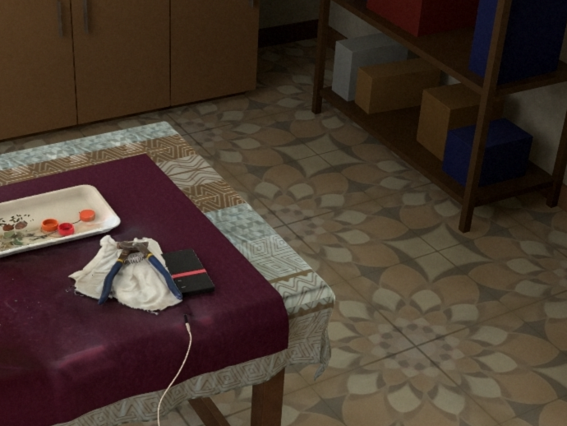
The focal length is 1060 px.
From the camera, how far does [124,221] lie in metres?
2.219

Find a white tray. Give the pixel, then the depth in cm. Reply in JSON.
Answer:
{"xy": [71, 203], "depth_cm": 225.9}

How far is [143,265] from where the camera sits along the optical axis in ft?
6.757

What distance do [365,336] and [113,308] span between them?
4.625 feet

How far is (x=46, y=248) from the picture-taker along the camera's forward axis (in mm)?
2118

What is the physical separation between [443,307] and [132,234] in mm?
1486

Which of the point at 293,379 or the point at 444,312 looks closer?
the point at 293,379

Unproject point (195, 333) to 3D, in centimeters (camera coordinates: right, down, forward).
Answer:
(-16.1, 22.2, 194.1)

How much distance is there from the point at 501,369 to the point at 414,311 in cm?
35.4

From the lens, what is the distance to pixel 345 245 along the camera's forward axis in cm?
366.3

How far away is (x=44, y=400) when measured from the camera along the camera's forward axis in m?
1.810

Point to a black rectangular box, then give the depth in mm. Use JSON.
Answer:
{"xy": [182, 264], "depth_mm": 2073}

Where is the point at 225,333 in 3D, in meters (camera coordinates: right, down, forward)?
(-0.108, 0.225, 1.966)

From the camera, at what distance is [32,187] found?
2318mm

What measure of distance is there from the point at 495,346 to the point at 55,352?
1.744 metres

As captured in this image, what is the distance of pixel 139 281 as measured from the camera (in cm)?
201.7

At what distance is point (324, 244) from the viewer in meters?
3.660

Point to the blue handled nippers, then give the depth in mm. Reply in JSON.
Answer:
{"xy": [156, 263], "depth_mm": 2040}

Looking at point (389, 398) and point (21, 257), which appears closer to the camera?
point (21, 257)

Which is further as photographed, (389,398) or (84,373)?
(389,398)
